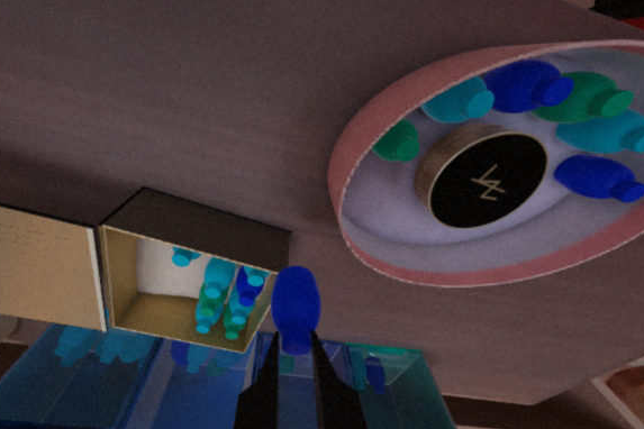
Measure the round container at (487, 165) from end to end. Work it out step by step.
Real size ≈ 7.7 cm
Edges: (446, 133), (515, 210)
Size in the image = √((515 - 446)² + (210 - 133)²) = 103 px
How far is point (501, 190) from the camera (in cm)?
15.9
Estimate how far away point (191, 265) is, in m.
0.23
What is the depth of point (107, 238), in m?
0.16
